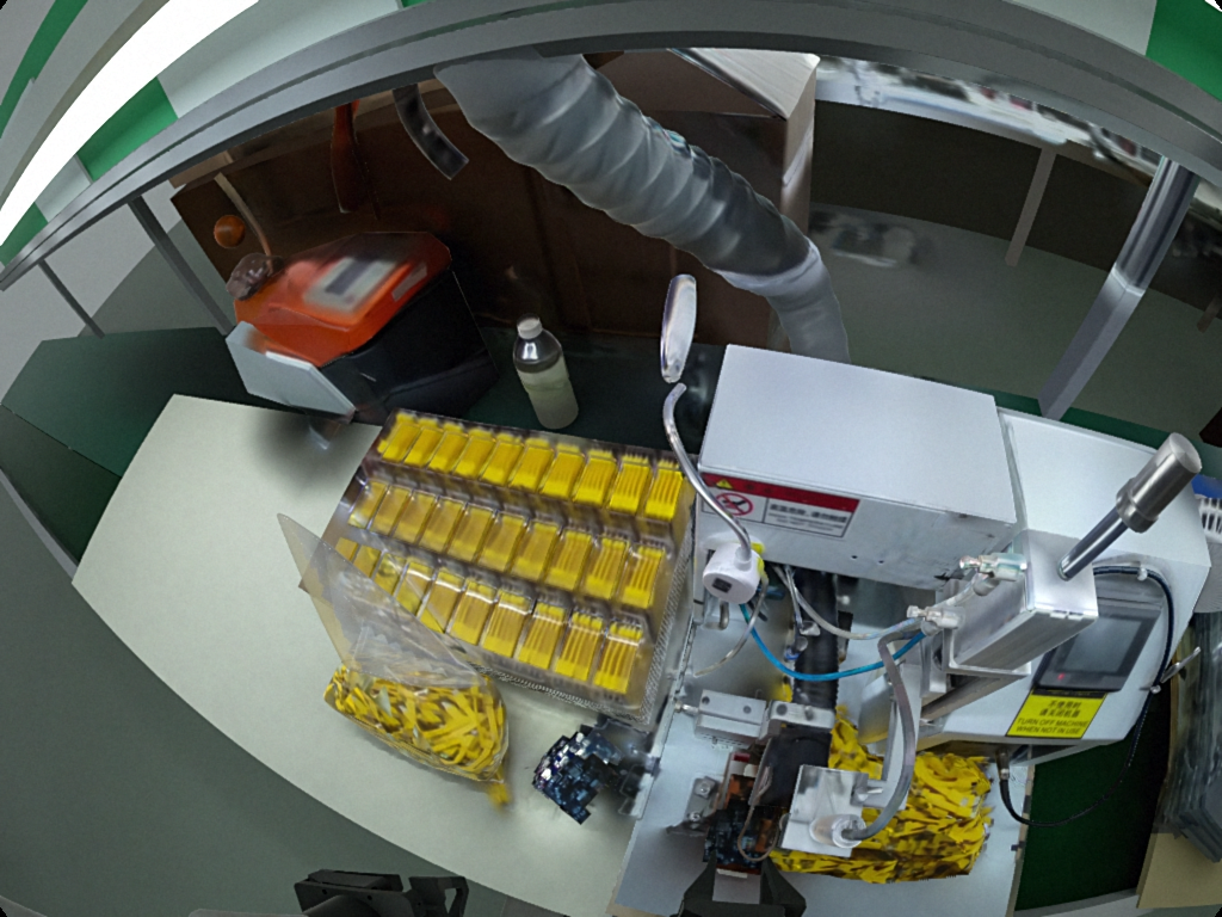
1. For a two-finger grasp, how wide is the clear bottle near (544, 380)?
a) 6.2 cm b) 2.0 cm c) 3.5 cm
a)
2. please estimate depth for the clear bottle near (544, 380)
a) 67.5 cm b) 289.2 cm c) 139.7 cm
a)
